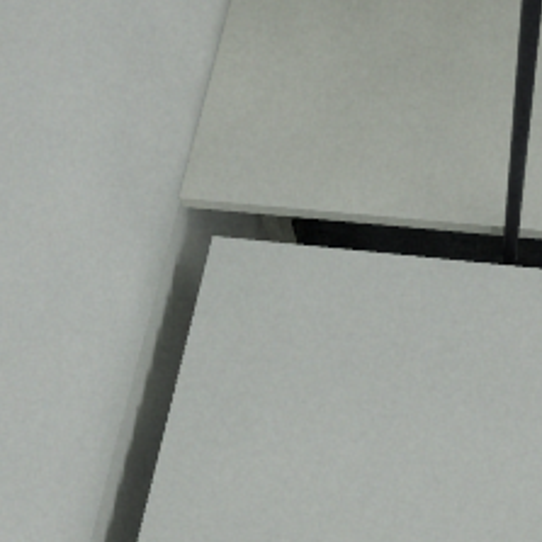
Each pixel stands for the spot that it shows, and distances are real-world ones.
Pixel (188,190) and pixel (480,105) are 0.4 meters apart.
Pixel (353,113) and pixel (130,346) are 0.4 meters apart.
Pixel (356,283) and pixel (122,200) are 0.3 meters apart.
In camera coordinates, pixel (480,105) has a depth of 1.3 meters.
Along the camera's viewing axis, pixel (188,190) is 1.3 meters out.
